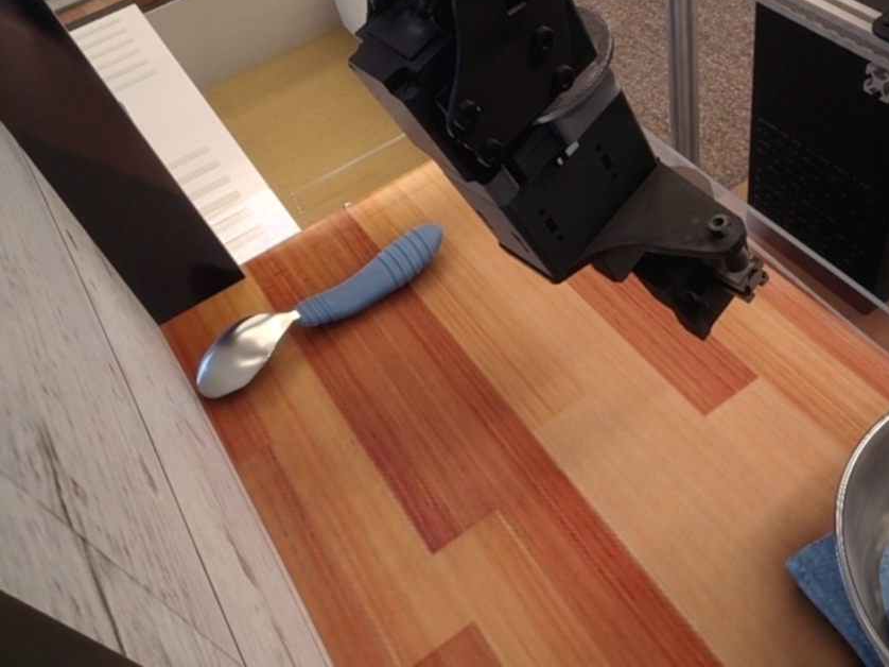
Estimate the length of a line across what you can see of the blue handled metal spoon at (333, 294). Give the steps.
Real span ≈ 13.0 cm
Opposite edges: (197, 380), (440, 227)
Span in the image = √((440 − 197)² + (380 − 227)²) = 287 px
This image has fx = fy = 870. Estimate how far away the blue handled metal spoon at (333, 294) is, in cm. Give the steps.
Depth = focal length × real span ÷ span in the image = 870 × 13.0 ÷ 287 = 39.4 cm
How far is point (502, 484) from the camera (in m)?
0.343
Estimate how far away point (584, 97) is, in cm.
20.8
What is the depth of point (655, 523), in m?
0.323
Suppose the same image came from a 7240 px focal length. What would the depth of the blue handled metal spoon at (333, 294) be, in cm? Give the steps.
Depth = focal length × real span ÷ span in the image = 7240 × 13.0 ÷ 287 = 327.9 cm
